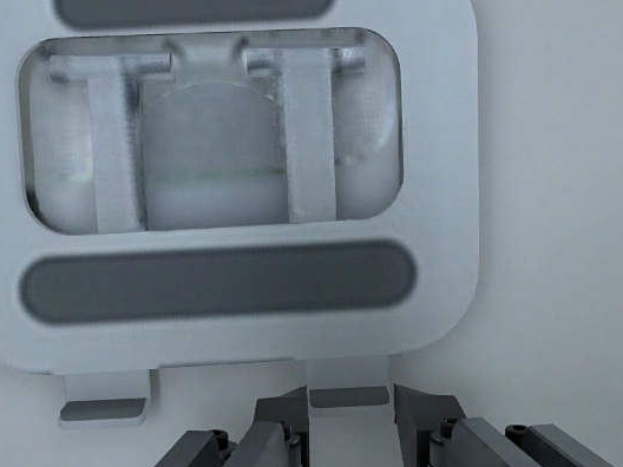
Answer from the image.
Distance (the white tablet stand seen at (244, 112), the point at (457, 144)) (meters): 0.063
lens-to-white tablet stand seen at (244, 112) distance (meters): 0.235
depth at the point at (457, 144) (meters): 0.228
the point at (457, 317) to the point at (585, 466) dist (meters): 0.103
the point at (457, 317) farther than the point at (481, 439) by (meters): 0.090
distance from camera to the point at (78, 34) (meters): 0.221
